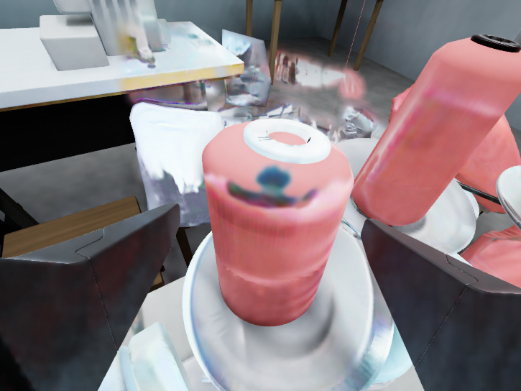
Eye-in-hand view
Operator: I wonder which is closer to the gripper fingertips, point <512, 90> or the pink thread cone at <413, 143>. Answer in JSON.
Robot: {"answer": "pink thread cone at <413, 143>"}
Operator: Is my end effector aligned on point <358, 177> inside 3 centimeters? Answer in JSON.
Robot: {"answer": false}
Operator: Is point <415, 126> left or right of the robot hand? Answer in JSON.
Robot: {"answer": "right"}
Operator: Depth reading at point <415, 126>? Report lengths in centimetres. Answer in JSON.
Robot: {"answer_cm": 15.1}
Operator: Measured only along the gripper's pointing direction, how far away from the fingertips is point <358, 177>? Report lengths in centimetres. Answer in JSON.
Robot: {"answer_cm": 9.4}
